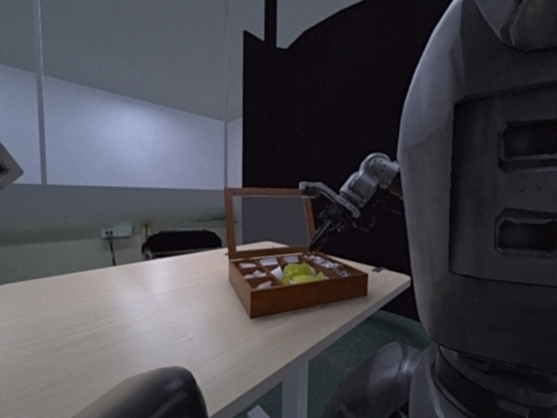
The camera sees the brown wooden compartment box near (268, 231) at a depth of 63.6cm.
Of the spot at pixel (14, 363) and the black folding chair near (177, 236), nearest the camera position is the spot at pixel (14, 363).
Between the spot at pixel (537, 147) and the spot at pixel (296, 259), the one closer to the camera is the spot at pixel (537, 147).
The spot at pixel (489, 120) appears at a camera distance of 14.5cm.
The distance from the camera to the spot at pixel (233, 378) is 26.9cm.
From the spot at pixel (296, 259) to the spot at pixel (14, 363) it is 51.6cm.
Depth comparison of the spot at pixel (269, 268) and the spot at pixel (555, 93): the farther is the spot at pixel (269, 268).
